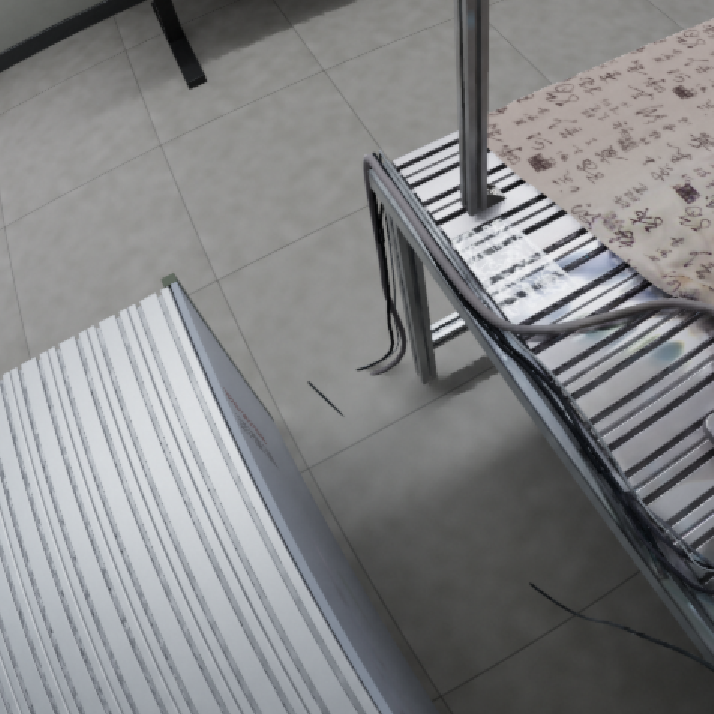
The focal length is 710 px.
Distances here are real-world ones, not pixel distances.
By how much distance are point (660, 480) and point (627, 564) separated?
2.483 ft

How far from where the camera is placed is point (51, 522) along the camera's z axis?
1.00 metres

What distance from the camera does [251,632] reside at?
0.91 m

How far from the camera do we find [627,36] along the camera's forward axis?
213.7cm

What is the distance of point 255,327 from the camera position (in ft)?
6.06

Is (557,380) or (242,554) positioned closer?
(557,380)

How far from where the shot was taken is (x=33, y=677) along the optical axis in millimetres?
898

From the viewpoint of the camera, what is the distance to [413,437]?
165.8 cm

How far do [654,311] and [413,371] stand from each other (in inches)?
34.40

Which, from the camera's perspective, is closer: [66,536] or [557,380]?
[557,380]

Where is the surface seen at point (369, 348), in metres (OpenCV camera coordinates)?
(0.032, -0.021, 1.774)

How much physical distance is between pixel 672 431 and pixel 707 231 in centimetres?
31.8

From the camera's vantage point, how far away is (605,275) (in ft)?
3.04

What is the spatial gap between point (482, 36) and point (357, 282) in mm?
1170

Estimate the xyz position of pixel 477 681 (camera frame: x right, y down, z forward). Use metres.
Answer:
(0.232, 0.698, 1.398)

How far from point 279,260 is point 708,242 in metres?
1.24

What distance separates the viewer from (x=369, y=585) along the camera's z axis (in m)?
1.52

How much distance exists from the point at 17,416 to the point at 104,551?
0.928 feet

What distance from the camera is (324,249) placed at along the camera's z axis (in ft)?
6.31

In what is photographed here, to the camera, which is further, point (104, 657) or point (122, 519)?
point (122, 519)

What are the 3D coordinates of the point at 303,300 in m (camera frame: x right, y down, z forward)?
(-0.140, -0.146, 1.862)
